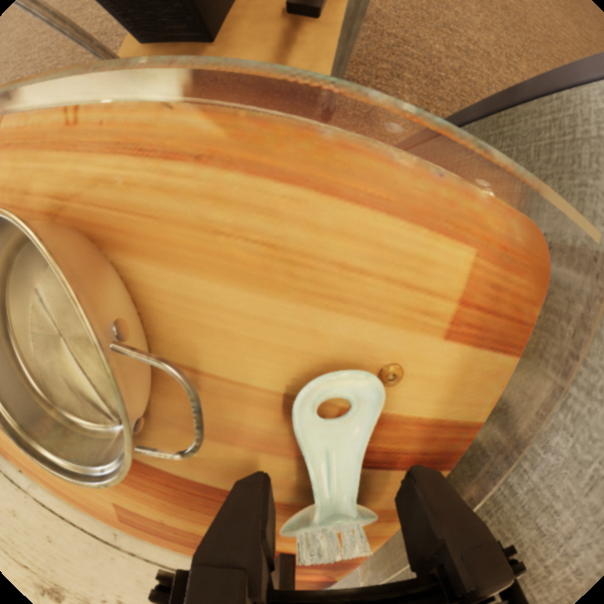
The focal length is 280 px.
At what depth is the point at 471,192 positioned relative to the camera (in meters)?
0.068

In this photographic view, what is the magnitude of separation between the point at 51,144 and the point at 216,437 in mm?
121

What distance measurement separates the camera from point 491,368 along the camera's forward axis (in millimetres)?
84

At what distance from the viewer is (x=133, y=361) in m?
0.066

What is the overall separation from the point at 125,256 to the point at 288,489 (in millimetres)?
106

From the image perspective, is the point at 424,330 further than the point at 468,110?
No

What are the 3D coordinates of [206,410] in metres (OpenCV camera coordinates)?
(-0.032, 0.037, 0.087)

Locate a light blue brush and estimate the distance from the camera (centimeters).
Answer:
(334, 442), 8.6 centimeters

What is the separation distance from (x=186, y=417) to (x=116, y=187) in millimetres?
78

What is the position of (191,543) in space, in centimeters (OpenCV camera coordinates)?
(-6.7, 14.8, 12.0)

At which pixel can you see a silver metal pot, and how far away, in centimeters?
(46,343), 8.0 centimeters

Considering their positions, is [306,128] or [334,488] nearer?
[306,128]

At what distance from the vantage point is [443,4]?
387 mm

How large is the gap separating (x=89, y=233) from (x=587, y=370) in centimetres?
18.9

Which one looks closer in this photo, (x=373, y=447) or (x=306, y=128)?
(x=306, y=128)

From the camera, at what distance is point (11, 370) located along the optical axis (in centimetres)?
7.6

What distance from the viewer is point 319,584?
0.142m

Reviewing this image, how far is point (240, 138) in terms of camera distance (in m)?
0.064

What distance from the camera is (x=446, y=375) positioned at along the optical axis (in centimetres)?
8.4
